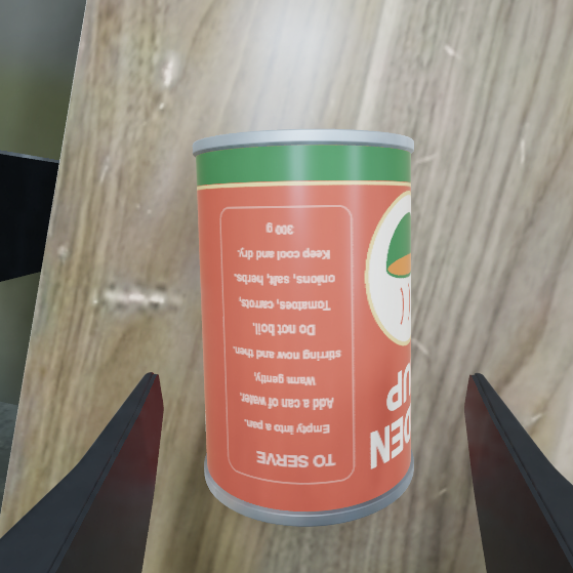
The point at <428, 356> and the soup can at <326, 243> sit about 0.09 m from each other.
The distance from the camera to the point at <14, 129> comes out to 1.05 m.
In camera coordinates, the soup can at <326, 243> has a depth of 0.12 m.
The z-distance from the camera to the point at <29, 99> is 1.03 m.
